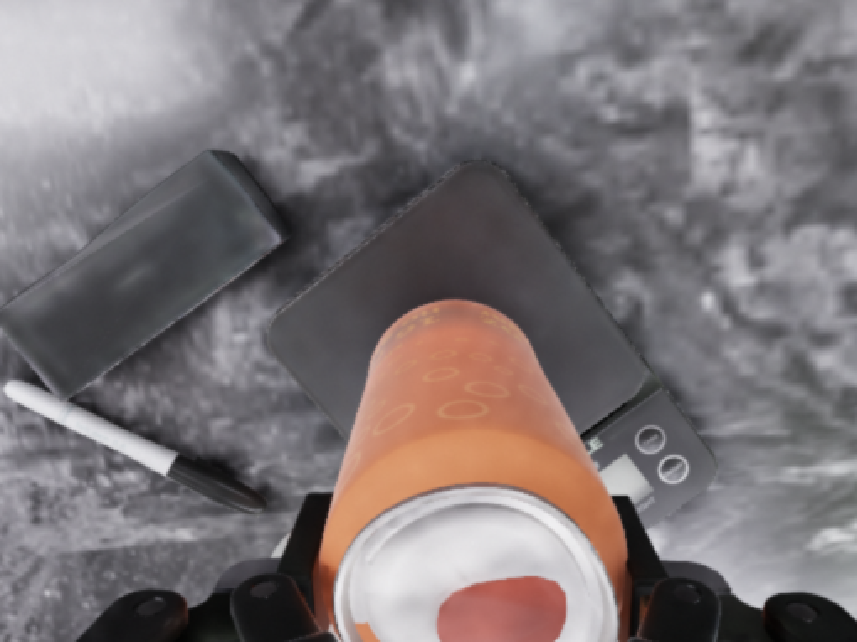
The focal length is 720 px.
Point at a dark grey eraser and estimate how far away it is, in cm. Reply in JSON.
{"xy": [207, 202], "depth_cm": 29.8}
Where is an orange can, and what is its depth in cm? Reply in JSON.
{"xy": [457, 508], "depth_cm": 12.9}
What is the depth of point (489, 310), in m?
0.264
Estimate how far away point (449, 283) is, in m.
0.307
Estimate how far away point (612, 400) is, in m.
0.319
